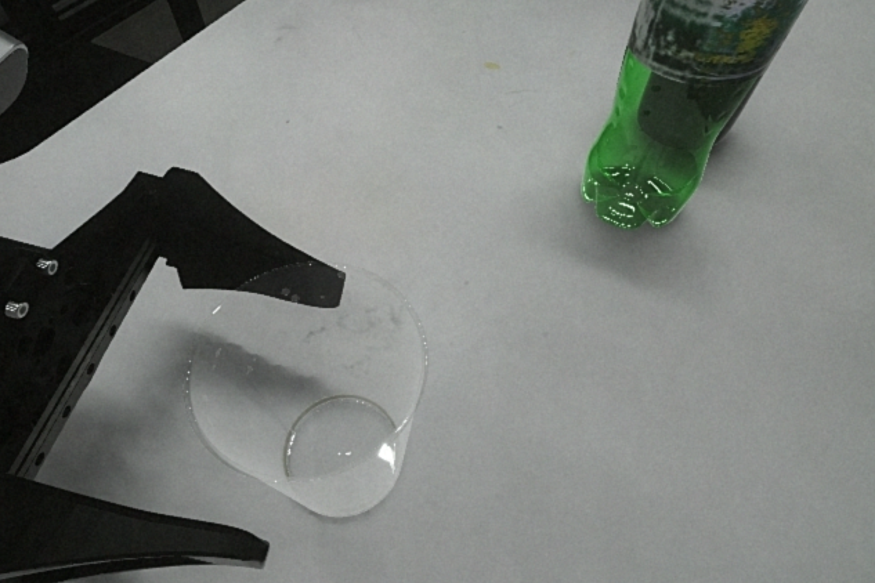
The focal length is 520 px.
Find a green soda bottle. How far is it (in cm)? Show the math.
Position in the image: (665, 75)
Endpoints: (629, 36), (743, 100)
Size in the image = √((743 - 629)² + (100 - 36)²) = 131 px
Actual size ≈ 6.0 cm
Depth = focal length × actual size / size in the image = 520 × 6.0 / 131 = 23.8 cm
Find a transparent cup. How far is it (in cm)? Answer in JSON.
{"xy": [326, 431], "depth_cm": 24.0}
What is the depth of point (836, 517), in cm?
21.2
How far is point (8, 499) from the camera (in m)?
0.126
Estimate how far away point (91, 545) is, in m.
0.131
